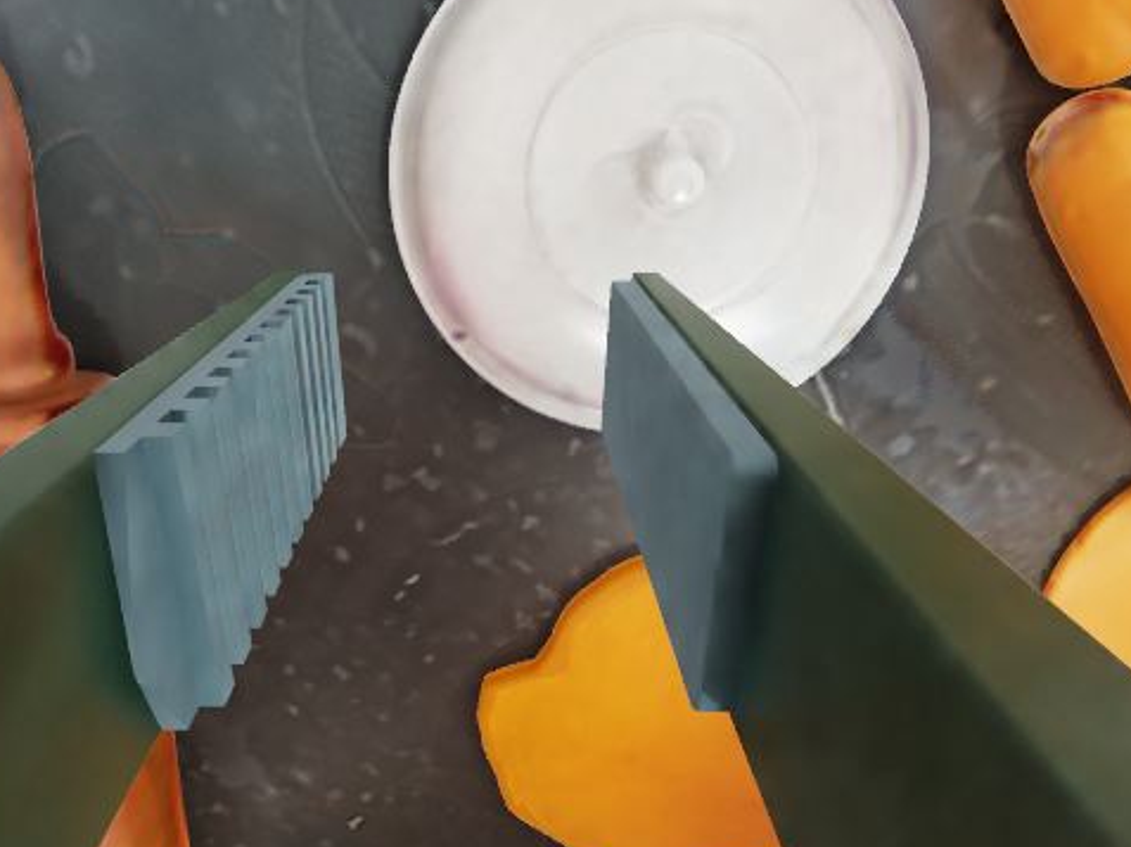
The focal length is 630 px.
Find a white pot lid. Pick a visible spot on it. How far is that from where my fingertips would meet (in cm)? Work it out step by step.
Where the fingertips would meet: at (468, 358), depth ≈ 8.7 cm
White pot lid: at (778, 84), depth ≈ 16.6 cm
Forward = object depth − fingertip depth = 16.6 − 8.7 = 7.9 cm
Right of the fingertips ≈ 7.8 cm
Down from the fingertips ≈ -7.0 cm
Total distance = √(forward² + right² + down²) = √(7.9² + 7.8² + (-7.0)²) = 13.1 cm
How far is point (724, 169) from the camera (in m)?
0.170
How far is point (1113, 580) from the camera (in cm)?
21.8
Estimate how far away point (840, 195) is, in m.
0.176
